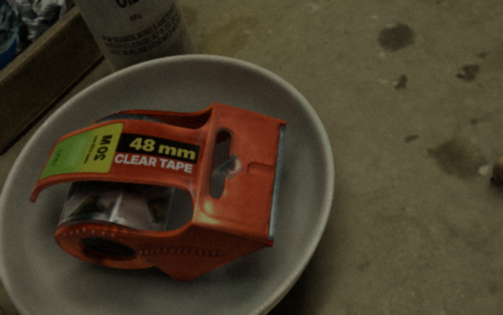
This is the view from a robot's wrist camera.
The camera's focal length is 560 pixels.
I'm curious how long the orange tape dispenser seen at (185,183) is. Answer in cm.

9.5 cm.

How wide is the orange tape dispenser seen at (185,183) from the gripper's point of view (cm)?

6.7 cm.

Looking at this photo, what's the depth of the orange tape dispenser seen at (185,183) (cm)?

21.0 cm.

